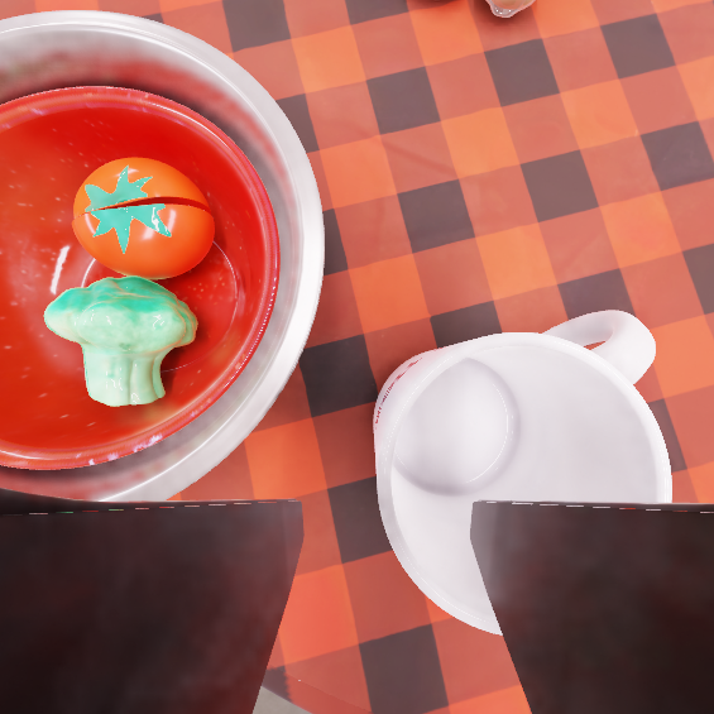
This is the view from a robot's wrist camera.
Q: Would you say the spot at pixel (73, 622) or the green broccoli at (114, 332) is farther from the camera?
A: green broccoli at (114, 332)
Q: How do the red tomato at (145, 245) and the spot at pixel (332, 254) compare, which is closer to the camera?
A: red tomato at (145, 245)
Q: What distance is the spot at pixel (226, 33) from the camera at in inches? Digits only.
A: 7.8
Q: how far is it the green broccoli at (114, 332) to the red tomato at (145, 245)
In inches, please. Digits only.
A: 1.7
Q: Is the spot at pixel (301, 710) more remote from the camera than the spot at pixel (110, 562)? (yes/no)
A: yes
